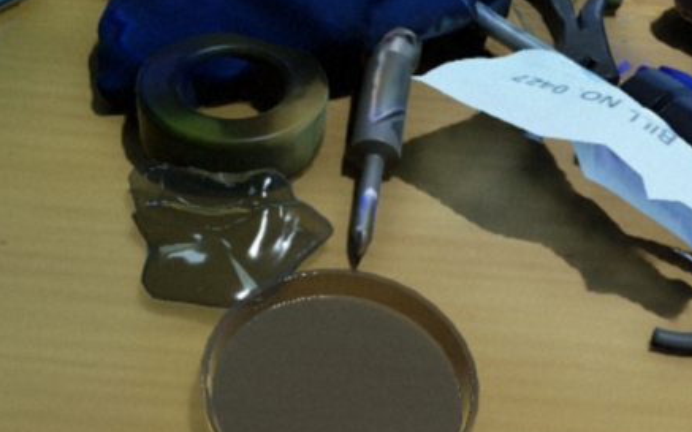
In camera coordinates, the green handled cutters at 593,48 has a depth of 25.4 cm.
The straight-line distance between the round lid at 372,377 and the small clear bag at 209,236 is 4.5 cm.
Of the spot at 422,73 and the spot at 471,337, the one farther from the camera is the spot at 422,73.
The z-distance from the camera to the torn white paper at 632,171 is 19.9 cm.
